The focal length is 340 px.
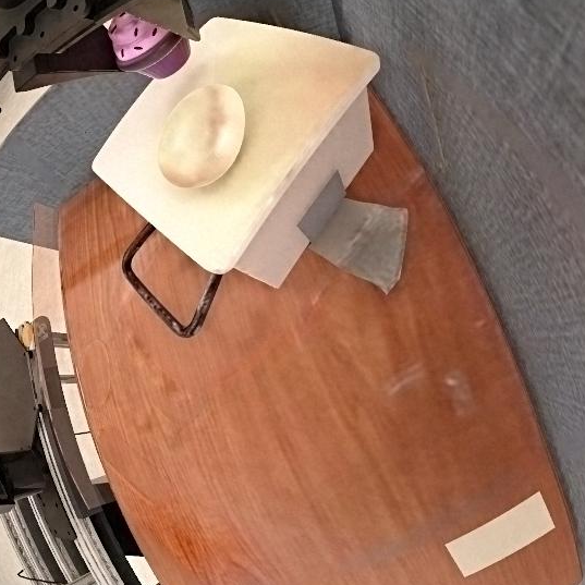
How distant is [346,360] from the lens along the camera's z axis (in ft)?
0.762

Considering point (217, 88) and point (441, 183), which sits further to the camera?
point (441, 183)

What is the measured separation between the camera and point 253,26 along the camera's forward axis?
181mm

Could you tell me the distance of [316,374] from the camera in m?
0.237

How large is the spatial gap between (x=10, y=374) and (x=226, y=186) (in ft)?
1.437

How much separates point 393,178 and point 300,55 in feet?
0.387

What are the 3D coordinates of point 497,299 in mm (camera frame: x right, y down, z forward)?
(152, 7, 223)

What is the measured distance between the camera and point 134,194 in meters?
0.182

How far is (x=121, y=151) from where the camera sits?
19.4 centimetres

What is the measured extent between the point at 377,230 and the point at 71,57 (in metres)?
0.226

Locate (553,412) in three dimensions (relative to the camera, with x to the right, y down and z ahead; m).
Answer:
(0.177, 0.089, 0.178)

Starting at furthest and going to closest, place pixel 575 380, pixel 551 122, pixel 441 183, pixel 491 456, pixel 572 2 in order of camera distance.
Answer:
pixel 441 183 → pixel 491 456 → pixel 575 380 → pixel 551 122 → pixel 572 2

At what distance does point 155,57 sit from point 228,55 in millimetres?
59

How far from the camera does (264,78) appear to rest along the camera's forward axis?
0.168 meters

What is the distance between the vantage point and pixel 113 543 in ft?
1.080

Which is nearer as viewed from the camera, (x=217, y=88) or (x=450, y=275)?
(x=217, y=88)

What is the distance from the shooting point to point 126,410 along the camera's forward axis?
28.4cm
